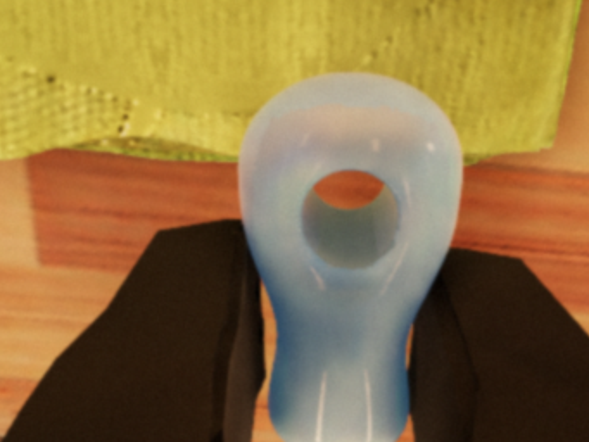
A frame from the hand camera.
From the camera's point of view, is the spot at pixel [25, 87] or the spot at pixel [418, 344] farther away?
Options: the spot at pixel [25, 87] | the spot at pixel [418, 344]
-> the spot at pixel [25, 87]
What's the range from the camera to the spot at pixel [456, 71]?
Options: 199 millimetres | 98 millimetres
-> 98 millimetres
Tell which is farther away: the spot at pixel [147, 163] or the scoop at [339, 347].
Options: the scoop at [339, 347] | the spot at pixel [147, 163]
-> the spot at pixel [147, 163]
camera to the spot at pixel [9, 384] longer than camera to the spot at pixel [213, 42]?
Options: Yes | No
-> Yes
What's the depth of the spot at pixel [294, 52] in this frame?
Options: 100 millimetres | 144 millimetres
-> 100 millimetres
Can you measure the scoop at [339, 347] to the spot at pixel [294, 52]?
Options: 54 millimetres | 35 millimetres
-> 54 millimetres
